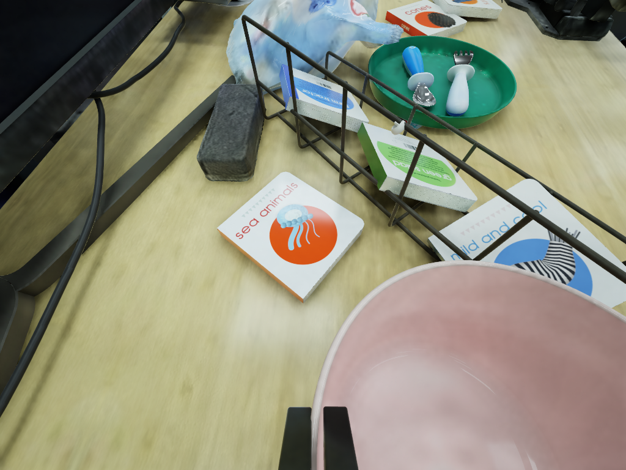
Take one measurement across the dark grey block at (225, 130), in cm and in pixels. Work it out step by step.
Physical size ≈ 5.7 cm
Edges: (207, 127), (260, 138)
Size in the image = √((260 − 207)² + (138 − 127)²) = 54 px
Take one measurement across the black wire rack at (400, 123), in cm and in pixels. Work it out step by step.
Physical size ≈ 10.7 cm
Edges: (387, 223), (449, 124)
Size in the image = √((449 − 387)² + (223 − 124)²) = 117 px
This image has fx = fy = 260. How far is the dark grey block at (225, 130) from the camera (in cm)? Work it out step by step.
Distance = focal length × physical size ÷ size in the image = 260 × 5.7 ÷ 54 = 27.4 cm
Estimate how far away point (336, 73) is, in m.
0.373
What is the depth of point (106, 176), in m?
0.277
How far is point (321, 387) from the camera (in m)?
0.077
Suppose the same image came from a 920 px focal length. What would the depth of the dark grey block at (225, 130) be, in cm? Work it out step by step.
Distance = focal length × physical size ÷ size in the image = 920 × 5.7 ÷ 54 = 97.1 cm
